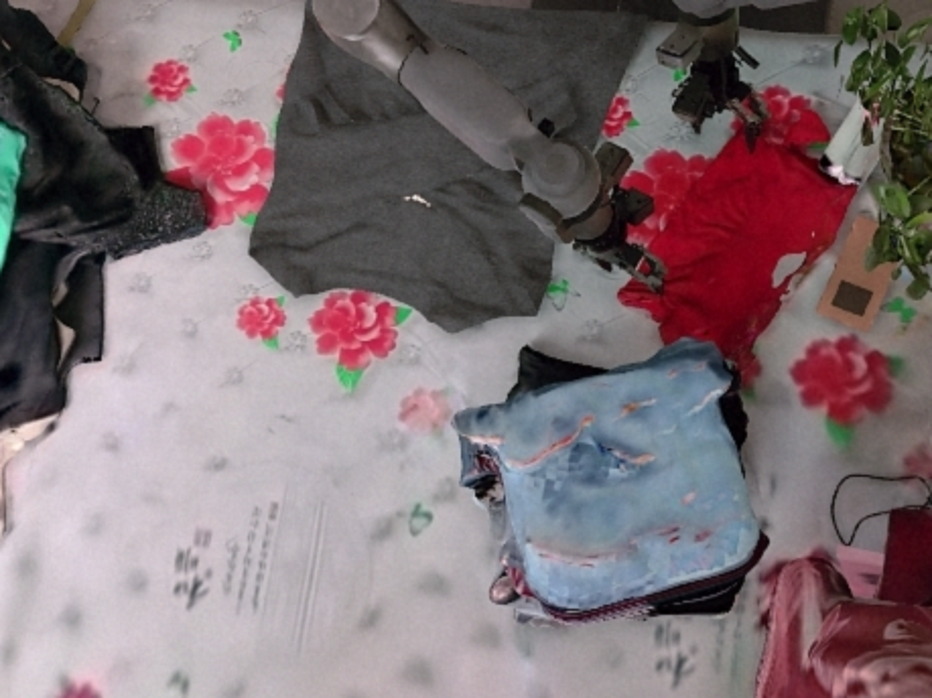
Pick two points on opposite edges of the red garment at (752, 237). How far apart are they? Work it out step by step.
True size ≈ 19.9 cm
Endpoints: (688, 192), (802, 272)
Size in pixels = √((802 - 688)² + (272 - 192)²) = 139 px
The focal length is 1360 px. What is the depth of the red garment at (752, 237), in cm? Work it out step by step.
Depth = focal length × true size / size in pixels = 1360 × 19.9 / 139 = 194.7 cm
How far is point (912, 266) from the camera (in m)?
1.687
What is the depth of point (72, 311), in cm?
210.4
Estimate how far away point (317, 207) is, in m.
2.065
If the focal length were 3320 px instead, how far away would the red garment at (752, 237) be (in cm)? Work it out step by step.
Depth = focal length × true size / size in pixels = 3320 × 19.9 / 139 = 475.3 cm
